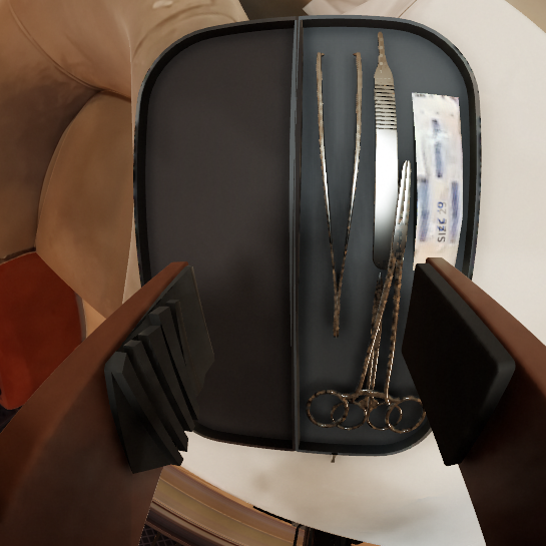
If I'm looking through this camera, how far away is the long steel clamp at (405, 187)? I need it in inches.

4.9 in

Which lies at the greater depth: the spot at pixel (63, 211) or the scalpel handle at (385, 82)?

The spot at pixel (63, 211)

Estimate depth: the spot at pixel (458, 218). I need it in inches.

4.7 in

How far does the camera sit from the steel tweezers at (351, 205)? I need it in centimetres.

12.9 cm

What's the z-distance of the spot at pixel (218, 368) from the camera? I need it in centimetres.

17.9 cm

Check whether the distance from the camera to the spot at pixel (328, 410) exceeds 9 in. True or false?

False

